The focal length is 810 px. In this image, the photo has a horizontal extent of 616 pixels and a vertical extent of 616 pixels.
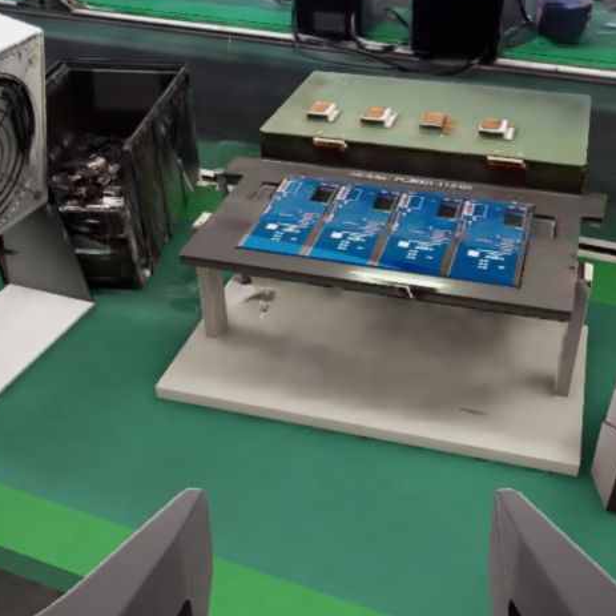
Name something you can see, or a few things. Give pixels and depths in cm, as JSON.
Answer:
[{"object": "blue circuit board panel", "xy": [486, 245], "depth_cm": 52.7}]

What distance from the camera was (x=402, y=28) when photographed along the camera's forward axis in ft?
4.200

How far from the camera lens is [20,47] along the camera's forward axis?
1.750 ft

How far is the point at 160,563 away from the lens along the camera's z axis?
0.287 ft

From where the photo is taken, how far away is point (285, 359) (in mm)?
601

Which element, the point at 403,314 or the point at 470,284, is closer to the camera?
the point at 470,284

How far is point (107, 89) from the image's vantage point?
0.822 meters

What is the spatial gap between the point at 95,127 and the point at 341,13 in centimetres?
54.5

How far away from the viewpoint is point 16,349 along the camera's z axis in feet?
2.089

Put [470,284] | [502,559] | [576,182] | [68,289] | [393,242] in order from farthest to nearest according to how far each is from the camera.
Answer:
[68,289]
[576,182]
[393,242]
[470,284]
[502,559]

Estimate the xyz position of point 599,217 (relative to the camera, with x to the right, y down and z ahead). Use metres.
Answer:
(0.201, -0.063, 0.555)

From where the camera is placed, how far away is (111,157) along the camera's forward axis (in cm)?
80.8

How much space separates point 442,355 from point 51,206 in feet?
1.054

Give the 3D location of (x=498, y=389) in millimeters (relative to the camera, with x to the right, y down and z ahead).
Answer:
(134, 57, 566)

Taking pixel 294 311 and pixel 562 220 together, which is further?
pixel 294 311

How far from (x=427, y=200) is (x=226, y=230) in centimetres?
14.4

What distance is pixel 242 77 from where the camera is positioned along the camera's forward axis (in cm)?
115.6

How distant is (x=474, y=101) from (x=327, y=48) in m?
0.625
